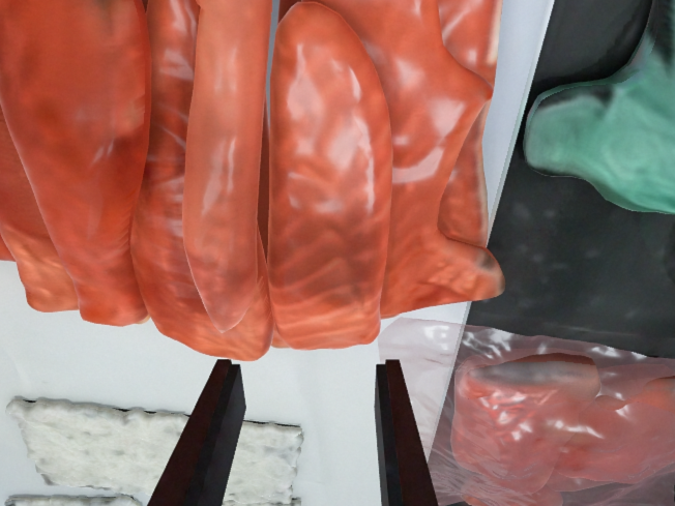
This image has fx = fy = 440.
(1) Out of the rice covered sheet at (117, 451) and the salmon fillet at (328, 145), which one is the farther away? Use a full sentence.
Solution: In this photo, of the rice covered sheet at (117, 451) and the salmon fillet at (328, 145), the more distant one is the rice covered sheet.
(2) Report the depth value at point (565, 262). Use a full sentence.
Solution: Seen from the camera, point (565, 262) lies at a depth of 22.6 centimetres.
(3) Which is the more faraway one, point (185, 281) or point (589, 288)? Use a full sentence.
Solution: Looking at point (185, 281) and point (589, 288), the one further back is point (589, 288).
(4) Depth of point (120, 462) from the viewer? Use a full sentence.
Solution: Seen from the camera, point (120, 462) lies at a depth of 32.8 centimetres.
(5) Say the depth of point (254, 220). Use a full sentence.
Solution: From the viewpoint of this photo, point (254, 220) is 14.8 centimetres away.
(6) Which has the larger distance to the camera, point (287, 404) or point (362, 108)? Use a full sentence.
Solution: Looking at point (287, 404) and point (362, 108), the one further back is point (287, 404).
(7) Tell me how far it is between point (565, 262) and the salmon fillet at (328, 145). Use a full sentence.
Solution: The straight-line distance between point (565, 262) and the salmon fillet at (328, 145) is 15.5 centimetres.
